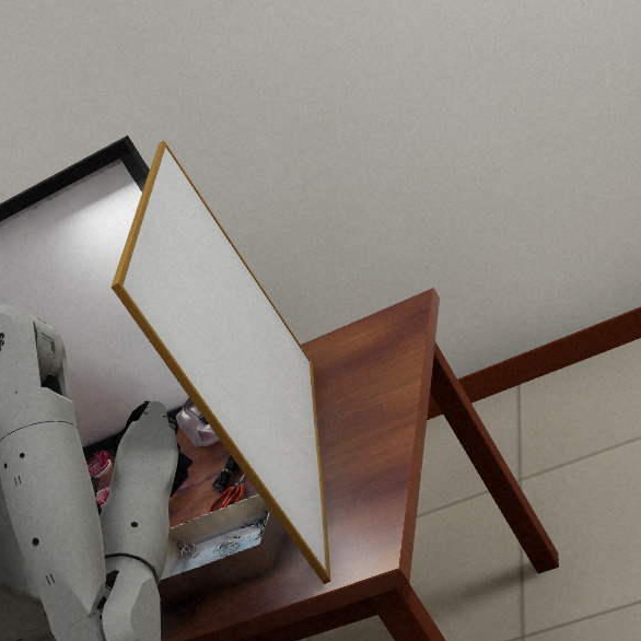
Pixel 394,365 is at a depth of 2.5m.
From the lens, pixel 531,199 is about 3.4m away.
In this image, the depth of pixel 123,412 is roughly 2.8m.
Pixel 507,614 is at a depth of 2.8m.
